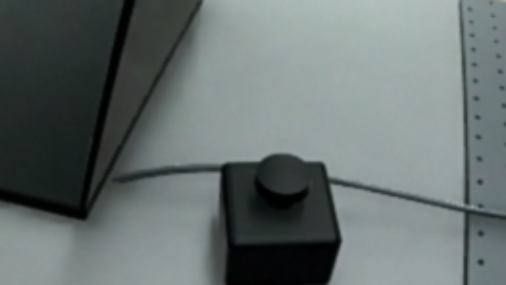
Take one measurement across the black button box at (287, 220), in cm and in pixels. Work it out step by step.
True span ≈ 8.2 cm
Opposite edges: (219, 223), (336, 219)
Span in pixels = sqrt((336 - 219)^2 + (223 - 219)^2) = 117 px
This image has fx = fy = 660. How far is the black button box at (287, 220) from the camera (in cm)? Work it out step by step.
Depth = focal length * true span / span in pixels = 660 * 8.2 / 117 = 46.3 cm
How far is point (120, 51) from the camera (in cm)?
37.5
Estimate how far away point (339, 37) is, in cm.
69.6
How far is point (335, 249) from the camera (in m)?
0.450
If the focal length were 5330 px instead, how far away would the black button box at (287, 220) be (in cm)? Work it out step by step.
Depth = focal length * true span / span in pixels = 5330 * 8.2 / 117 = 373.6 cm
